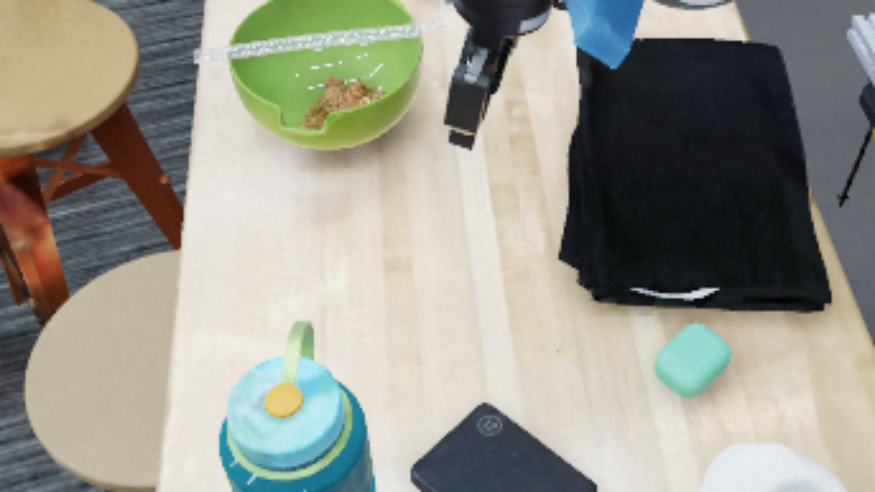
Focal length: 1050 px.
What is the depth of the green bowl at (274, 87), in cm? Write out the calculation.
Actual size ≈ 16.1 cm
Edges: (245, 107), (417, 87)
Size in the image = √((417 - 245)² + (107 - 87)²) = 173 px
Depth = focal length · actual size / size in the image = 1050 · 16.1 / 173 = 97.7 cm
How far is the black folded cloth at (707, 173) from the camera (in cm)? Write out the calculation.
Actual size ≈ 23.2 cm
Edges: (566, 169), (808, 177)
Size in the image = √((808 - 566)² + (177 - 169)²) = 242 px
Depth = focal length · actual size / size in the image = 1050 · 23.2 / 242 = 100.7 cm
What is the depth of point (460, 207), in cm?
100.3
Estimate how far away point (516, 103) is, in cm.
109.6
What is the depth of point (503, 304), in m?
0.932
